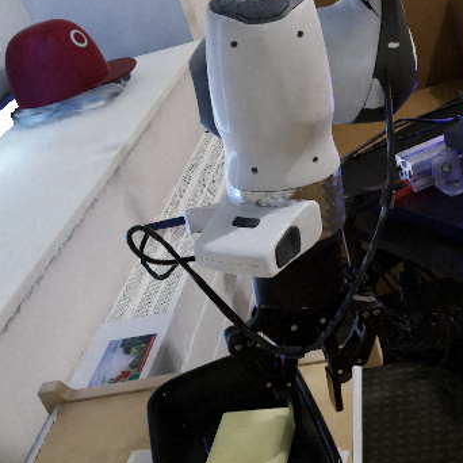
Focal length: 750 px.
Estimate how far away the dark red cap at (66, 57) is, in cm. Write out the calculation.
True size ≈ 17.2 cm
Edges: (51, 19), (80, 93)
Size in the image = √((80 − 51)² + (93 − 19)²) = 79 px
Distance = focal length × true size / size in the image = 750 × 17.2 / 79 = 163.3 cm
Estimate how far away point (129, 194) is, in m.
1.331
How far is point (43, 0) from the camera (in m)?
1.823
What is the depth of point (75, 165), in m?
1.278
